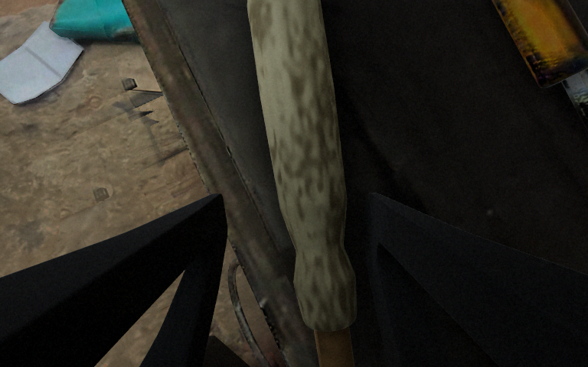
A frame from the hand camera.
**Question:** camera to the spot at pixel (164,331) distance pls
I need it in millimeters.
**Answer:** Around 59 millimeters

**Question:** Using depth, how far is the spot at pixel (256,291) from the spot at pixel (543,53) (millimeters)?
**Answer:** Around 130 millimeters

**Question:** I want to know how far the spot at pixel (293,358) is from the camera. I need it in millimeters.
**Answer:** Around 112 millimeters

**Question:** which is deeper the spot at pixel (192,295) or the spot at pixel (543,53)
**Answer:** The spot at pixel (543,53)

**Question:** Assess if the spot at pixel (256,291) is at a larger distance from the camera than the spot at pixel (320,349).
**Answer:** Yes

